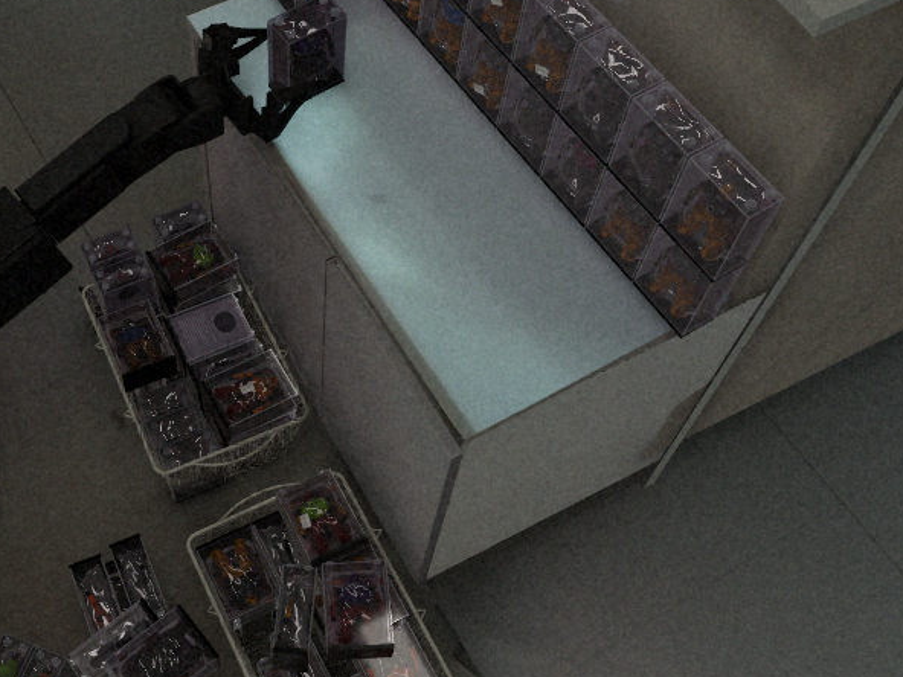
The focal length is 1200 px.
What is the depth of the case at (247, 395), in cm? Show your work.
Actual size ≈ 12.0 cm
Endpoints: (212, 412), (287, 376)
Size in the image = sqrt((287 - 212)^2 + (412 - 376)^2) = 83 px
Distance from the camera = focal length * actual size / size in the image = 1200 * 12.0 / 83 = 173.5 cm
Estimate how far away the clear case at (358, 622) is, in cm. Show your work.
Actual size ≈ 12.3 cm
Endpoints: (354, 561), (361, 658)
Size in the image = sqrt((361 - 354)^2 + (658 - 561)^2) = 97 px
Distance from the camera = focal length * actual size / size in the image = 1200 * 12.3 / 97 = 152.2 cm
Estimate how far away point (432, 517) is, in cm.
147.1
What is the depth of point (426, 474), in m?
1.421
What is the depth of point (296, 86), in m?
1.414
